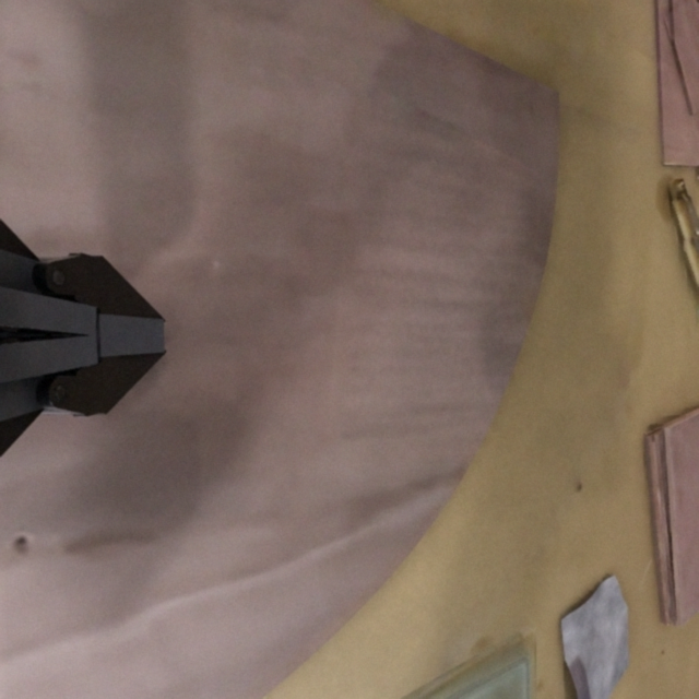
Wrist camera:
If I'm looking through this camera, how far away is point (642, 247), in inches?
About 14.1 in
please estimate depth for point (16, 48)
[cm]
About 15.7 cm
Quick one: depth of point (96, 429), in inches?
About 6.8 in
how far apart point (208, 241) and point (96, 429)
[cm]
About 9.0 cm
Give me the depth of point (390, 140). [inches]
About 9.2 in
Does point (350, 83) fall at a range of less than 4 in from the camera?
No
